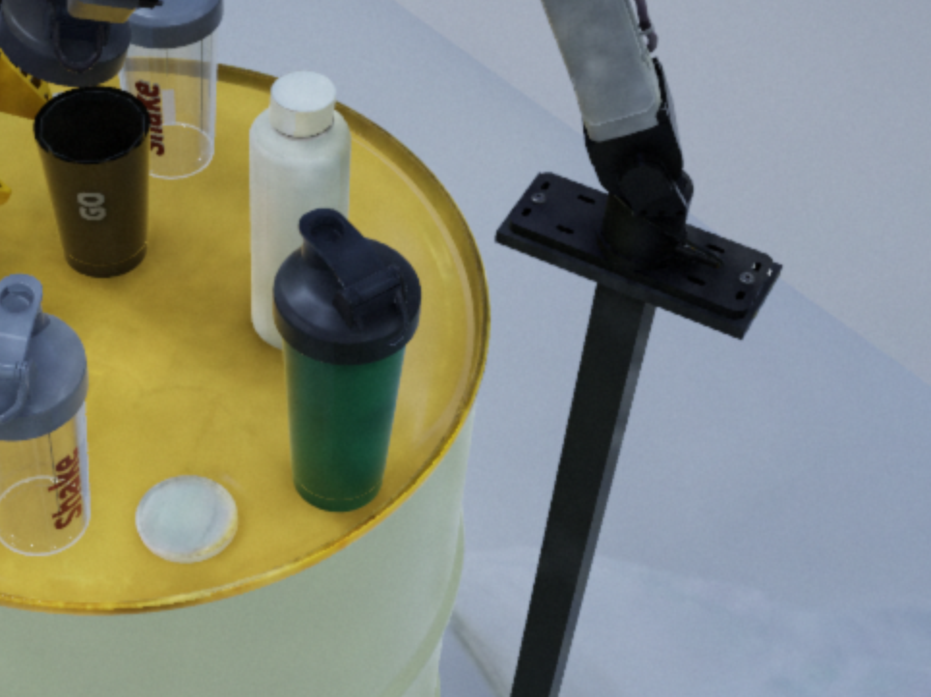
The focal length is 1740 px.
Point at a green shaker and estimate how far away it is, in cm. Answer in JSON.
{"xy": [329, 452], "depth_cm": 118.0}
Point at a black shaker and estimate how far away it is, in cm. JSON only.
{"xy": [105, 232], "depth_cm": 134.2}
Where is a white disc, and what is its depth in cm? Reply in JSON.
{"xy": [201, 524], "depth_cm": 122.7}
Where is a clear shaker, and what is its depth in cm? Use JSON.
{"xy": [24, 479], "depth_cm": 114.1}
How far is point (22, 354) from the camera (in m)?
1.077
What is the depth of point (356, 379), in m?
1.113
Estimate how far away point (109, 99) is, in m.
1.336
